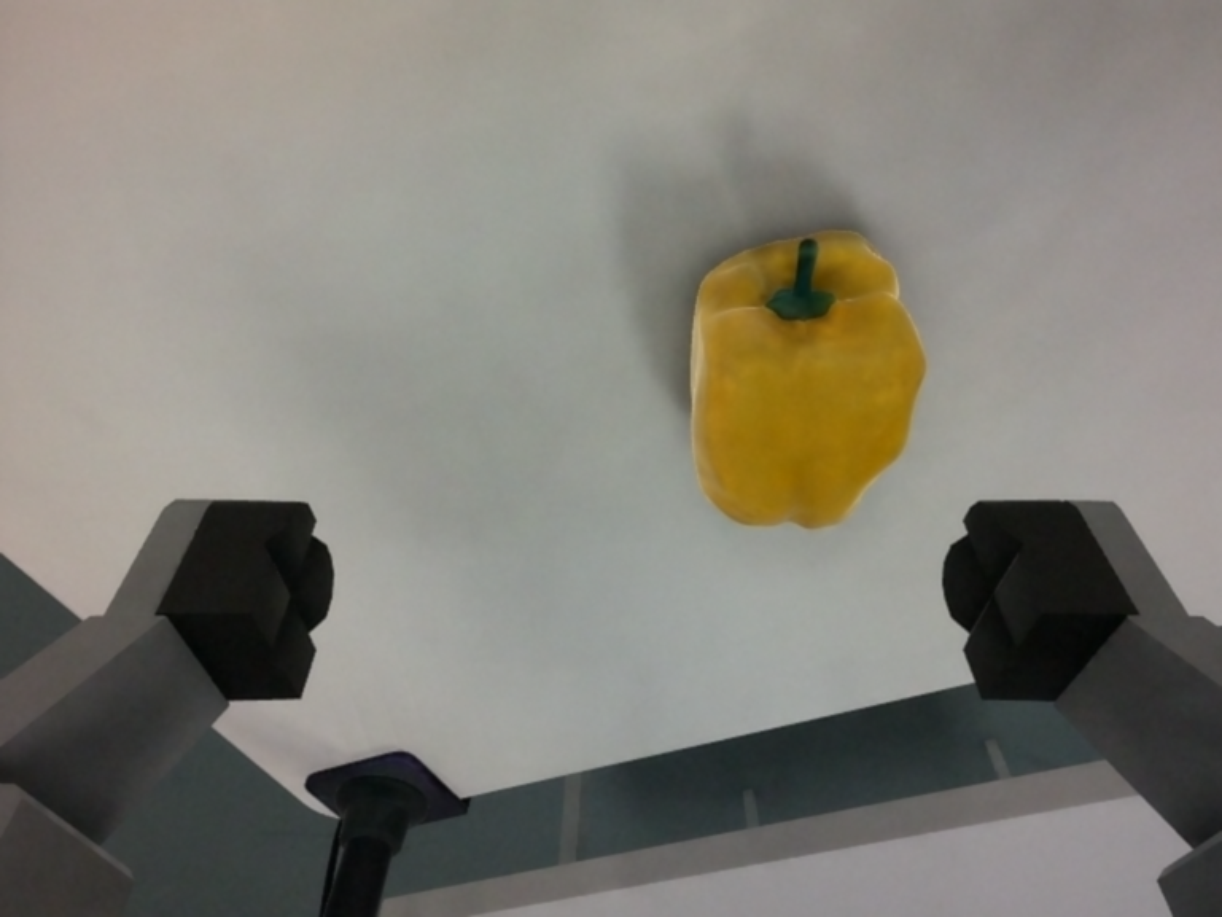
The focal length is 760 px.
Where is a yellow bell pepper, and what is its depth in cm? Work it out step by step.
Pixel: (837, 347)
Edge pixels: (690, 380), (922, 380)
Span in the image = 922 - 690 = 232 px
Physical span ~ 6.5 cm
Distance from the camera = focal length * physical span / span in the image = 760 * 6.5 / 232 = 21.3 cm
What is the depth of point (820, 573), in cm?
34.3
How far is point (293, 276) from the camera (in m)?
0.27
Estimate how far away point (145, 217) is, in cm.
25.4
